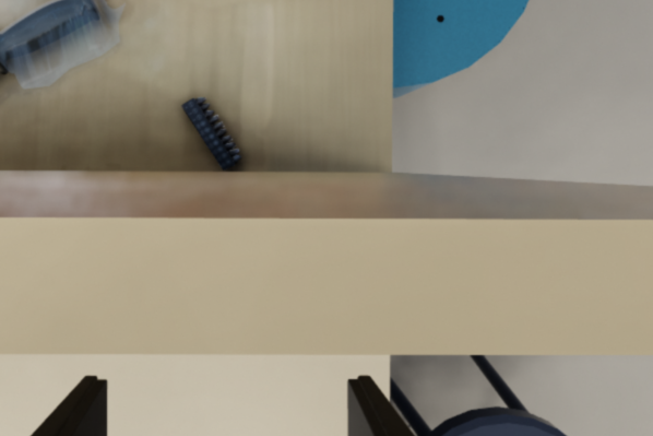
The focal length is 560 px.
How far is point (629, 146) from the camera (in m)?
1.285
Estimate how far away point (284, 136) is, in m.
0.528
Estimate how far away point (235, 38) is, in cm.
52.9
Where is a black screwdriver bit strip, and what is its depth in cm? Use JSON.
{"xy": [190, 107], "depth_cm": 51.7}
